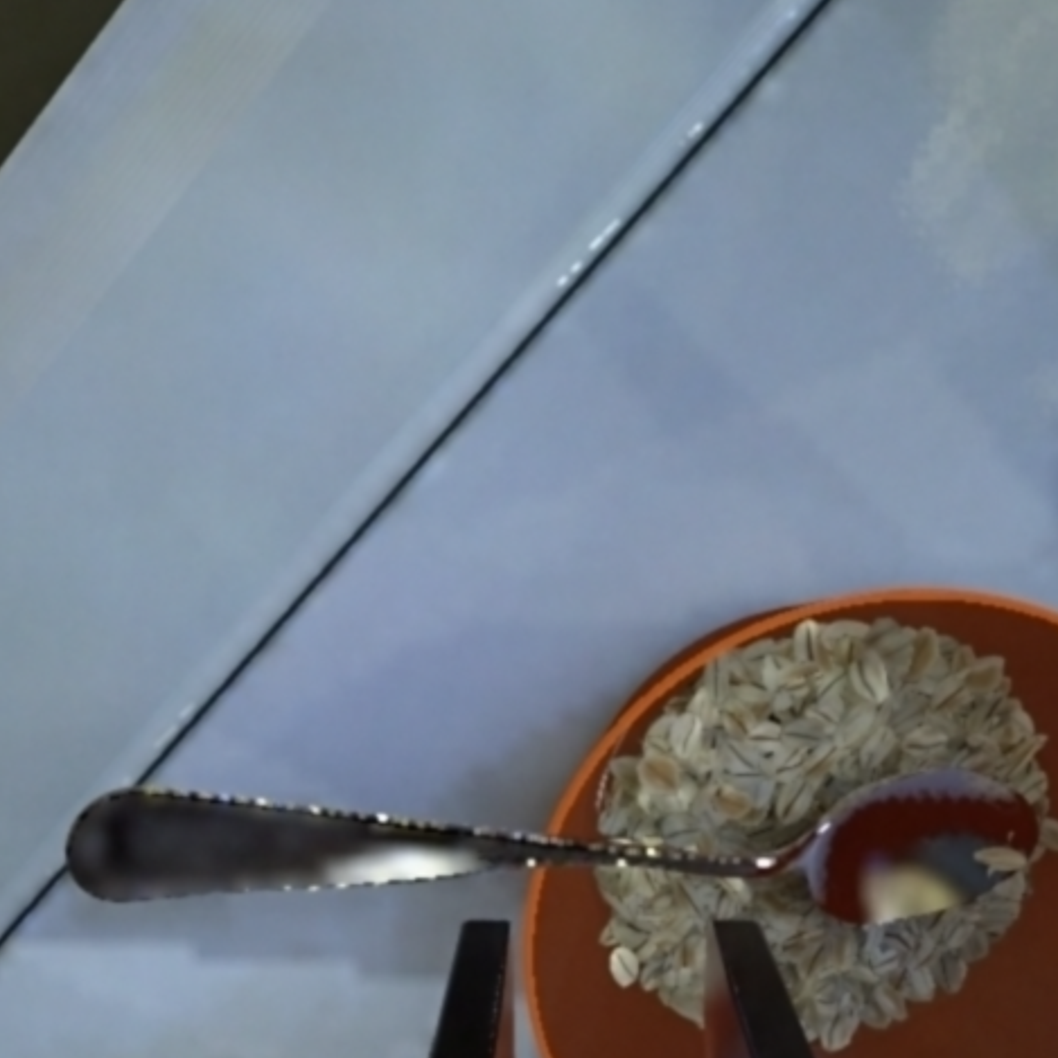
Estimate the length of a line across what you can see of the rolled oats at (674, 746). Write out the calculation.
True span: about 1.5 cm
Edges: (643, 753), (721, 736)
Span in the image = sqrt((721 - 643)^2 + (753 - 736)^2) = 80 px
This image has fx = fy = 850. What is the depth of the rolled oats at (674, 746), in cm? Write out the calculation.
Depth = focal length * true span / span in the image = 850 * 1.5 / 80 = 15.9 cm
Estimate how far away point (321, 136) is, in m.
0.154
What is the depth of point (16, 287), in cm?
15.8
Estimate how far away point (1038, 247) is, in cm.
16.2
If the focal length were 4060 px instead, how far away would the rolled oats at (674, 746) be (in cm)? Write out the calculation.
Depth = focal length * true span / span in the image = 4060 * 1.5 / 80 = 76.1 cm
